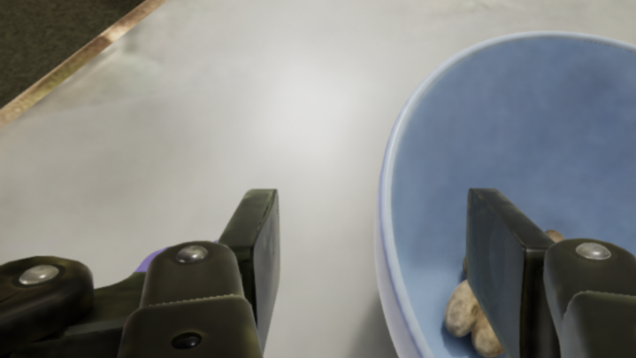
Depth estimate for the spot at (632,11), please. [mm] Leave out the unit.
327
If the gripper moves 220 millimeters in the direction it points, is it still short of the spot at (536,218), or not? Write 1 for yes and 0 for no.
0
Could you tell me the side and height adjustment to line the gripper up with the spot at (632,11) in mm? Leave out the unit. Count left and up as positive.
-173, 60
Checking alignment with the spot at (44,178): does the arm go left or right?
left
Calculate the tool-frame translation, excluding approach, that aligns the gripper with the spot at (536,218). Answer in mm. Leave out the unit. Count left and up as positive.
-73, -30
